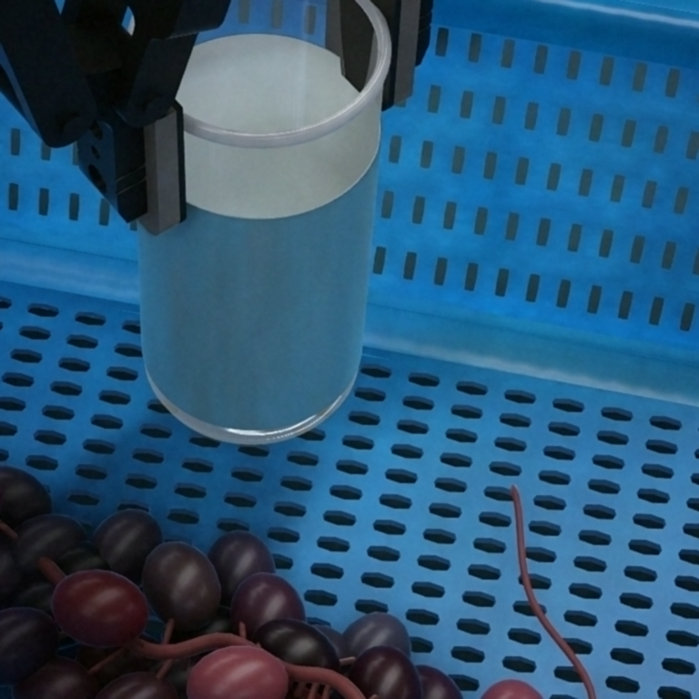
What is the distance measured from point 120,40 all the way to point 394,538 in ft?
0.553

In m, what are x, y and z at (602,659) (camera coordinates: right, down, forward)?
(0.057, 0.070, 0.635)

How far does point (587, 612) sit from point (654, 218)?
0.093 metres

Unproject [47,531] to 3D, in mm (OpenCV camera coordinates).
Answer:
(-68, 41, 628)

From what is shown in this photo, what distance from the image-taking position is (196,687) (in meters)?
0.583

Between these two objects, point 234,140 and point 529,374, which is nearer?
point 234,140

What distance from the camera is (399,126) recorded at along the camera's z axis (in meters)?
0.652

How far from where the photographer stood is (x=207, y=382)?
61.0 centimetres

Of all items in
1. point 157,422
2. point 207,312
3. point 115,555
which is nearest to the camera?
point 207,312

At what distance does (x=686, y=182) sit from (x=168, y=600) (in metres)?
0.154

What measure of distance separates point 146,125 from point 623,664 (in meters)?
0.184

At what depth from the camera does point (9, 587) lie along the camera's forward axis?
0.625 metres

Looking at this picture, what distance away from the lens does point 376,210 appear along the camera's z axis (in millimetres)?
669

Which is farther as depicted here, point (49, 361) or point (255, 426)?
point (49, 361)

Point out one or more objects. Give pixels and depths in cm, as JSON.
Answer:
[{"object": "blue basket", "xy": [55, 274], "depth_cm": 69.5}]

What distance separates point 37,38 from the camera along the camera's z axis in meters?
0.493

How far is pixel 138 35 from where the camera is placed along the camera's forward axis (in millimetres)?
516

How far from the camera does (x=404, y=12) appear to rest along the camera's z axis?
1.846 ft
